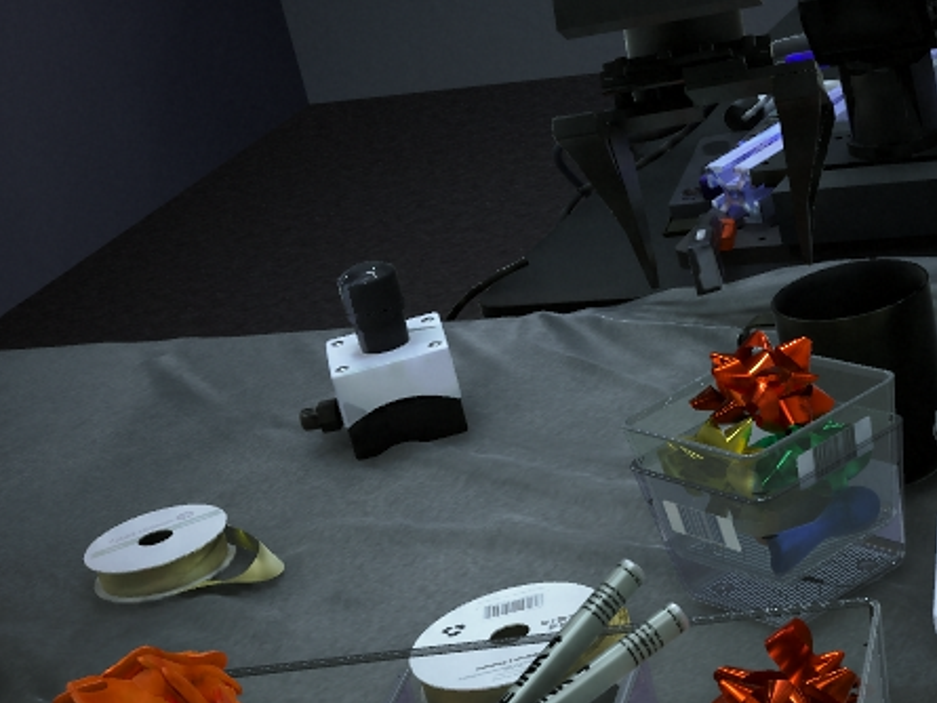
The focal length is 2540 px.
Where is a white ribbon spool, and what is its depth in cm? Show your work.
Position in the image: (133, 552)
Edge pixels: (88, 567), (256, 536)
Apparent size = sqrt((256 - 88)^2 + (567 - 536)^2) = 171 px
Physical size ≈ 9.4 cm
Distance from the camera = focal length * physical size / apparent size = 2540 * 9.4 / 171 = 139.6 cm
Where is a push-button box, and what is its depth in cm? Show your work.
Position in the image: (388, 398)
Edge pixels: (344, 273), (391, 446)
Apparent size = sqrt((391 - 344)^2 + (446 - 273)^2) = 179 px
Physical size ≈ 10.7 cm
Distance from the camera = focal length * physical size / apparent size = 2540 * 10.7 / 179 = 151.8 cm
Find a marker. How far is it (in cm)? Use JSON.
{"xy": [596, 613], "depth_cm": 112.0}
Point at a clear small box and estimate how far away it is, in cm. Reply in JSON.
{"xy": [866, 415], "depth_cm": 119.6}
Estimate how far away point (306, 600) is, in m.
1.362
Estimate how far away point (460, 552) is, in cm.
137.7
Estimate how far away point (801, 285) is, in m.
1.349
